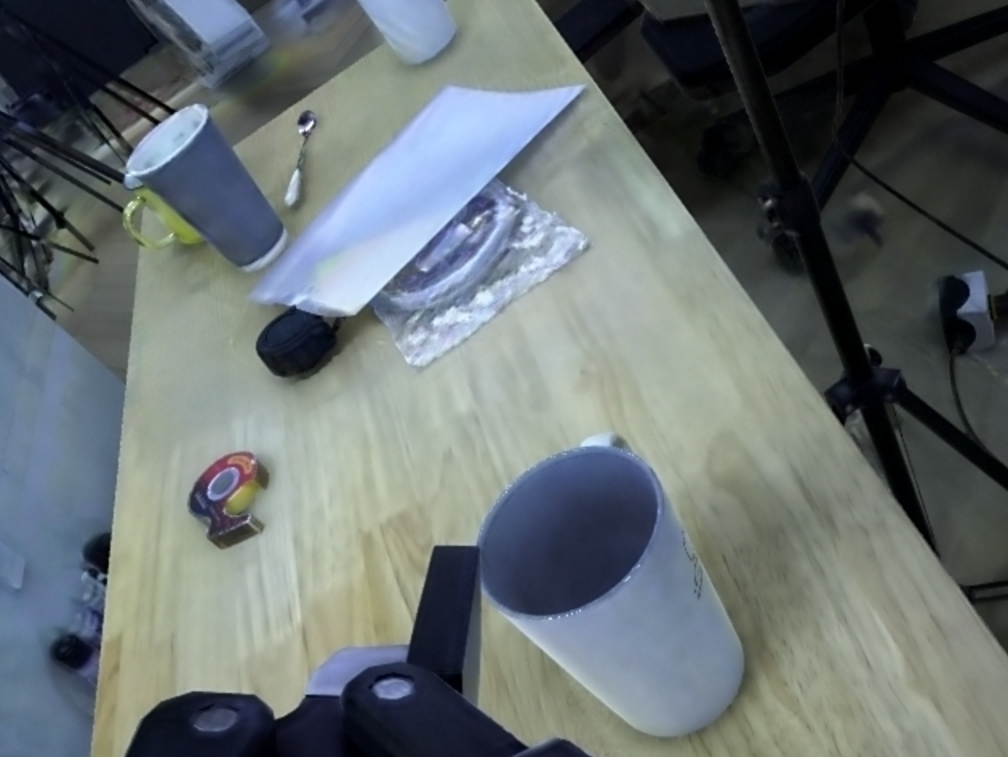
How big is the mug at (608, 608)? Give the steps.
Physical span ≈ 14.1 cm
Edge pixels: (534, 465), (675, 736)
Apparent span = sqrt((675 - 534)^2 + (736 - 465)^2) = 305 px
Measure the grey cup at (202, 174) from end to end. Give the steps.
Physical span ≈ 15.5 cm
Edge pixels: (155, 127), (279, 251)
Apparent span = sqrt((279 - 155)^2 + (251 - 127)^2) = 175 px
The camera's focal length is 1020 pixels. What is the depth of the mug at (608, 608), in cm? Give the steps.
Distance from the camera = focal length * physical span / apparent span = 1020 * 14.1 / 305 = 47.2 cm
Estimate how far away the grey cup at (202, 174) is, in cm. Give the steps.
Distance from the camera = focal length * physical span / apparent span = 1020 * 15.5 / 175 = 90.3 cm
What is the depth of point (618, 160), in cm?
79.0
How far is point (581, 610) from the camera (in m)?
0.384
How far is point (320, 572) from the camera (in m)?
0.672
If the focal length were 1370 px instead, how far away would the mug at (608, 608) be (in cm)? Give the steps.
Distance from the camera = focal length * physical span / apparent span = 1370 * 14.1 / 305 = 63.3 cm
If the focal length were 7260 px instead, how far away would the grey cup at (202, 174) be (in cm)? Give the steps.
Distance from the camera = focal length * physical span / apparent span = 7260 * 15.5 / 175 = 643.0 cm
